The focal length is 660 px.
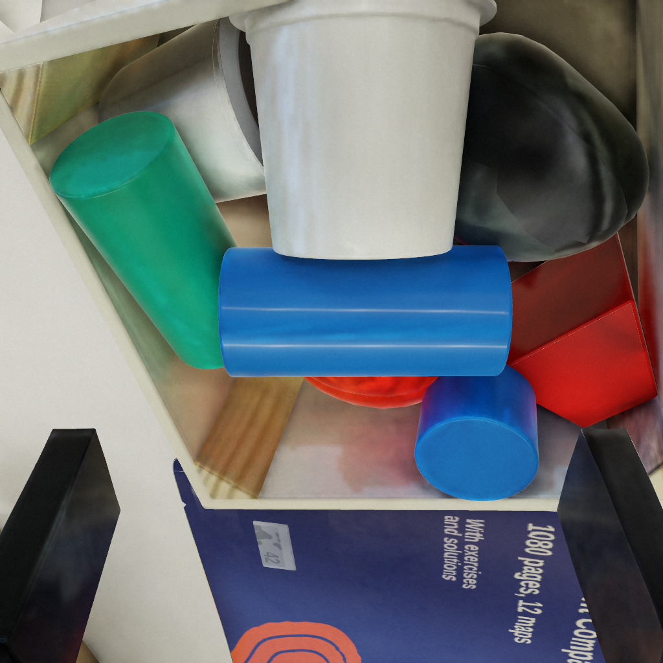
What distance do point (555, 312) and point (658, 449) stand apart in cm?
4.0

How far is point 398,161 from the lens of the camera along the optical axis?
0.116m

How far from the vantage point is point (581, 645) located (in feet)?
0.759

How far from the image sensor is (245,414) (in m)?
0.207

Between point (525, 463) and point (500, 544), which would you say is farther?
point (500, 544)

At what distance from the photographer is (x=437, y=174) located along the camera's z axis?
0.395 feet

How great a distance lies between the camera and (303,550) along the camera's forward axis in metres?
0.232

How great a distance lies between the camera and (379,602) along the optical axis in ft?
0.792

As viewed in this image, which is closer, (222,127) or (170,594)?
(222,127)

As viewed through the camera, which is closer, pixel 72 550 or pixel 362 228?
pixel 72 550

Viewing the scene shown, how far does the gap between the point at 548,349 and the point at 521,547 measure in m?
0.078

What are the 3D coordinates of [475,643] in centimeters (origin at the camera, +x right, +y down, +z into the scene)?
(5.3, 11.5, 24.5)

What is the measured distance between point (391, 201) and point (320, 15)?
0.107 feet

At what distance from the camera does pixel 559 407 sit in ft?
0.569

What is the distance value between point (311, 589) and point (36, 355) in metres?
0.142

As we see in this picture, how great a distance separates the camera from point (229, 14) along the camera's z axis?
0.112 metres

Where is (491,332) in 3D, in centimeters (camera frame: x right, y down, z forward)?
(3.2, 0.0, 13.5)
